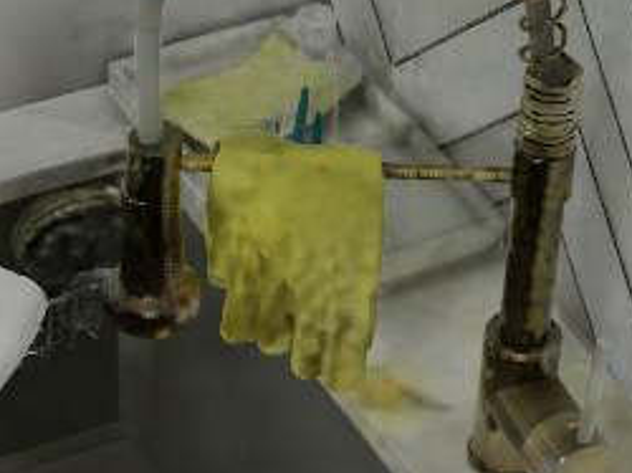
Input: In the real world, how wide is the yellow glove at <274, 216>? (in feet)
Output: 0.3 ft.
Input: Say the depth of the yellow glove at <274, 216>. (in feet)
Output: 5.7 ft.
